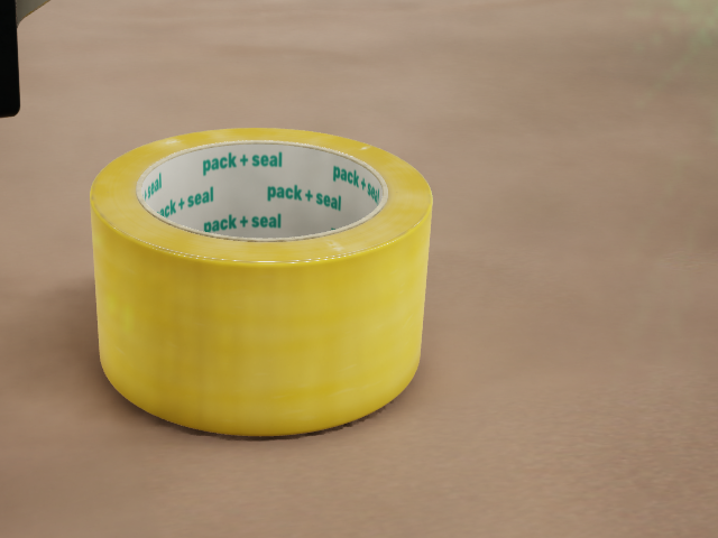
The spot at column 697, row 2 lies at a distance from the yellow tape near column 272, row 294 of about 62.0 centimetres.
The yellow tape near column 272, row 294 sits 33.2 centimetres from the camera.
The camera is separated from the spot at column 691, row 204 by 52.9 centimetres.
